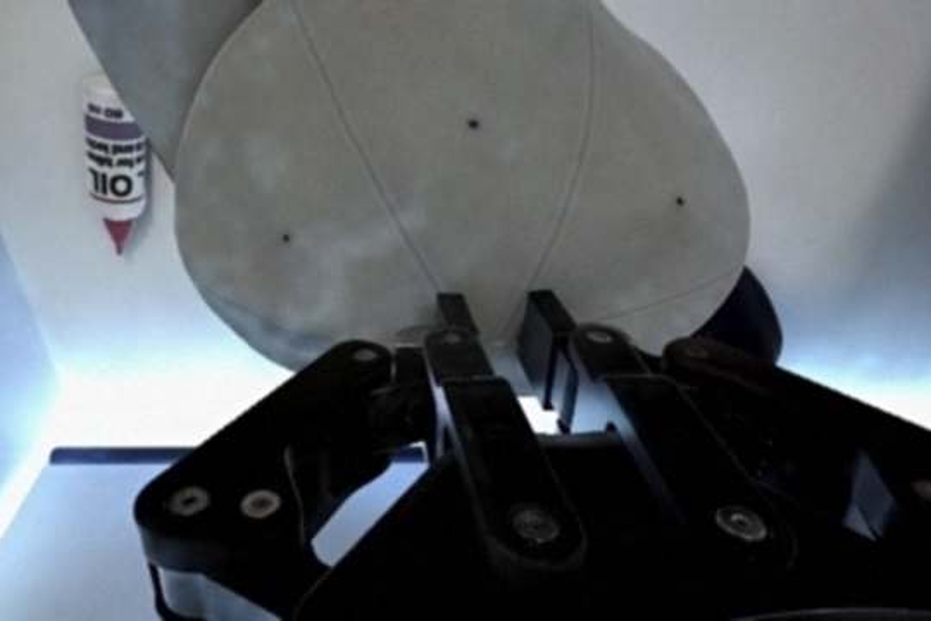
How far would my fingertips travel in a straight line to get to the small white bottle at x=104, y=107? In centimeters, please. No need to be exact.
approx 36 cm
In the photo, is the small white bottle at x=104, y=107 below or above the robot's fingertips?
above
